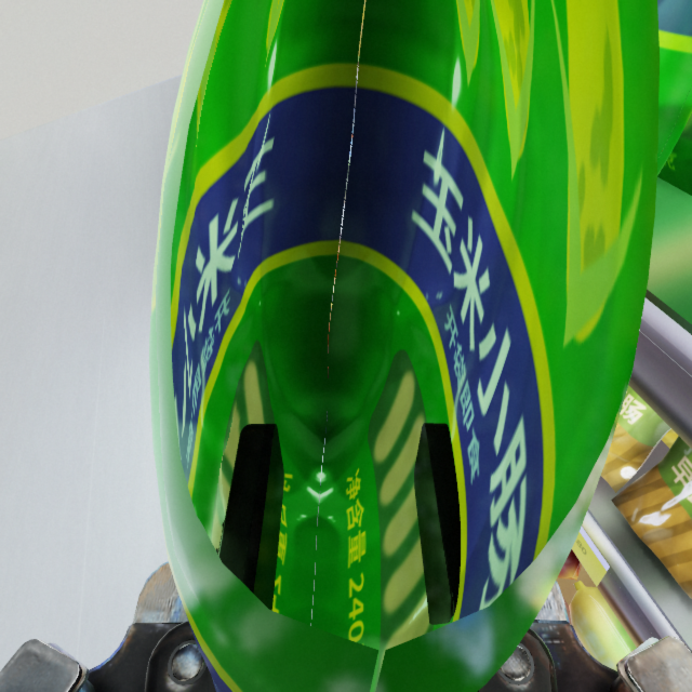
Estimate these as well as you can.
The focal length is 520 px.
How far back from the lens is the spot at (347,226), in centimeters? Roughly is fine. Approximately 13 cm.
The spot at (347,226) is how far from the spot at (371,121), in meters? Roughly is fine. ~0.03 m
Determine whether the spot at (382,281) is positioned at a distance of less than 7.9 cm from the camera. no
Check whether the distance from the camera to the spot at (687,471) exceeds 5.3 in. yes
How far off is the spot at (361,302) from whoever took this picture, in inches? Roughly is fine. The spot at (361,302) sits about 6 in away.
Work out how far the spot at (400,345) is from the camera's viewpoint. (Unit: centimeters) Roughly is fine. Its depth is about 14 cm.
